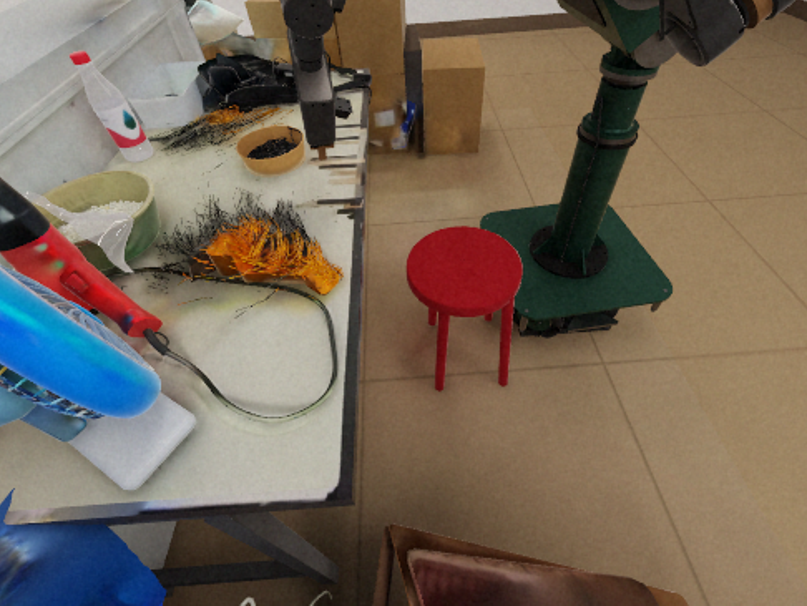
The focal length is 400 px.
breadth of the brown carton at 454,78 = 0.300m
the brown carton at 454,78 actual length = 0.611m
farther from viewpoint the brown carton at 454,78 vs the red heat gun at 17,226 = the brown carton
